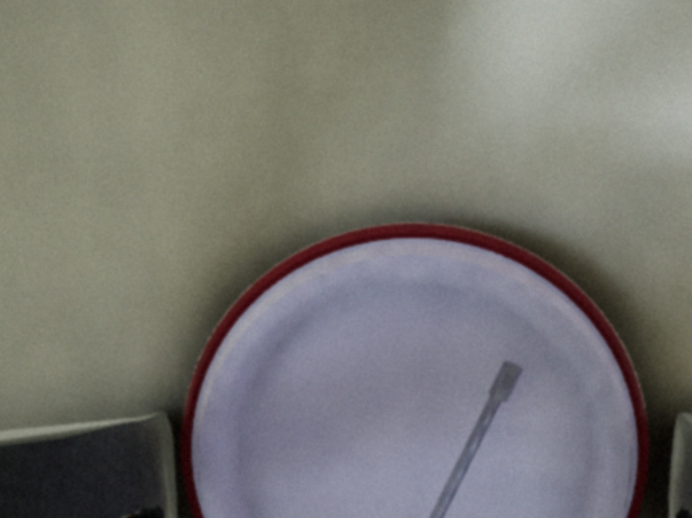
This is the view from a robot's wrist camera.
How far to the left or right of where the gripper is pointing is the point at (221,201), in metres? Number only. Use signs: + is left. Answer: 0.021
